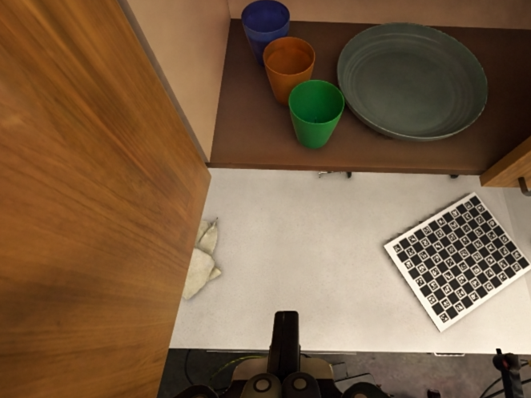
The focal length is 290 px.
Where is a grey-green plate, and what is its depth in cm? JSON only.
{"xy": [440, 88], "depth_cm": 50.9}
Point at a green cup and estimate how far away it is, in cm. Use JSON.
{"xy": [310, 107], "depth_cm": 45.5}
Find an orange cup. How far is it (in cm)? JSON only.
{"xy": [287, 68], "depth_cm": 48.8}
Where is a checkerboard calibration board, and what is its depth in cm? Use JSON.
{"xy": [468, 275], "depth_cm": 90.4}
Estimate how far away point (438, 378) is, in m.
1.579
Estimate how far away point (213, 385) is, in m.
1.540
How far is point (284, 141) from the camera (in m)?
0.471
